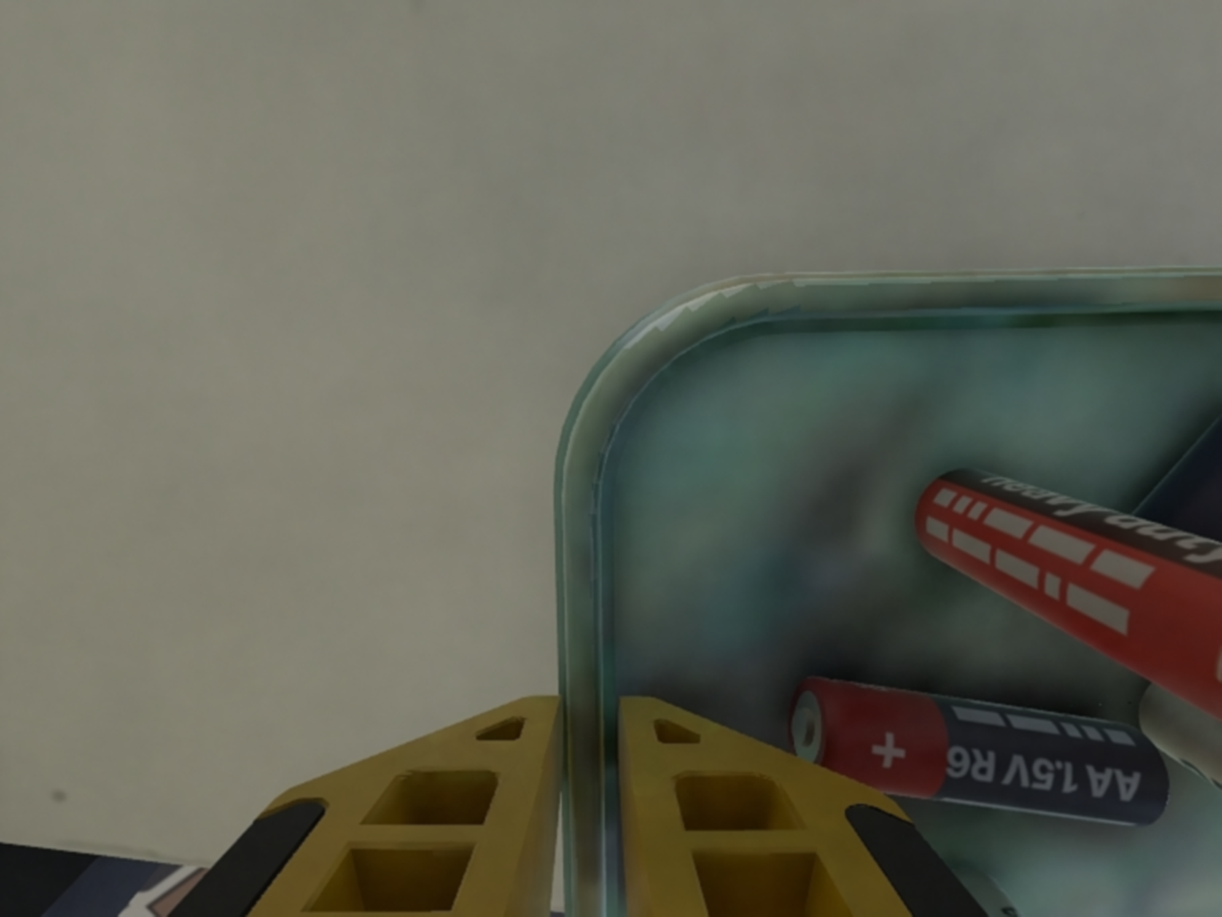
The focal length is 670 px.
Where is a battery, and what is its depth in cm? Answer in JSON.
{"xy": [1148, 623], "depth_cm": 5.5}
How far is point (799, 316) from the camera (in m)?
0.085
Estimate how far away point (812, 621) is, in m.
0.095
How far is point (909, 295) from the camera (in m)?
0.082
